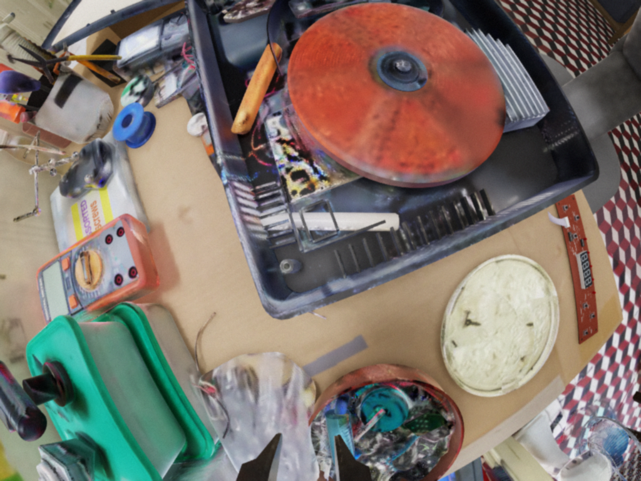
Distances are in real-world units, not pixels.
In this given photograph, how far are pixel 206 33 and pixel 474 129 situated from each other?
0.876 feet

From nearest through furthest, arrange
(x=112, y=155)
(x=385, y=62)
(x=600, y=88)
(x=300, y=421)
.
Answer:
(x=385, y=62) < (x=300, y=421) < (x=112, y=155) < (x=600, y=88)

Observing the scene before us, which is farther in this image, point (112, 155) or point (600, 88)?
point (600, 88)

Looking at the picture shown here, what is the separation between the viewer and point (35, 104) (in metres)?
0.216

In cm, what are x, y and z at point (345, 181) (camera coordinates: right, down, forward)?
(1.8, -4.2, 19.5)

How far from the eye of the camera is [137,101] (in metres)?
0.293

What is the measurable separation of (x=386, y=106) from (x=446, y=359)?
0.228 meters

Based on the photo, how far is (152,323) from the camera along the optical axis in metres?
0.237

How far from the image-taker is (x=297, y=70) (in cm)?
17.0

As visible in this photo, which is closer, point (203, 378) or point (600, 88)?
point (203, 378)

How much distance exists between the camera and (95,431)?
5.75 inches

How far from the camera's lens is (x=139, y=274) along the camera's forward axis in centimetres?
22.1

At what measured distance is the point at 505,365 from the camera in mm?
235

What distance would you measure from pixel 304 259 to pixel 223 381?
0.147 meters

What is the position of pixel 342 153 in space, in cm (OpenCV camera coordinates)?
(1.3, -5.2, 16.3)

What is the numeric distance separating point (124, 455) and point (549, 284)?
1.438 ft

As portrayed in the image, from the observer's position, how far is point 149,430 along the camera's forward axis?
0.561 feet
